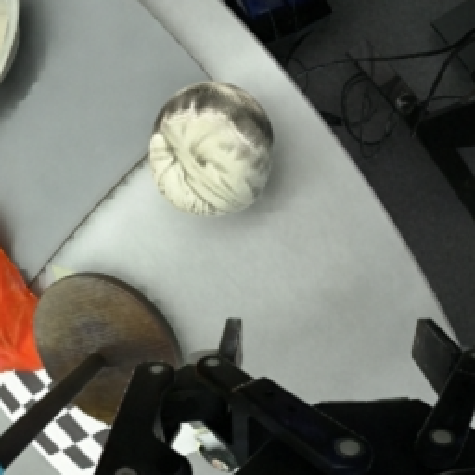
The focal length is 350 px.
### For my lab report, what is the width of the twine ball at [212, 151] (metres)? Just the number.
0.076

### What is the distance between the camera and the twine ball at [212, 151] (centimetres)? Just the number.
18.6

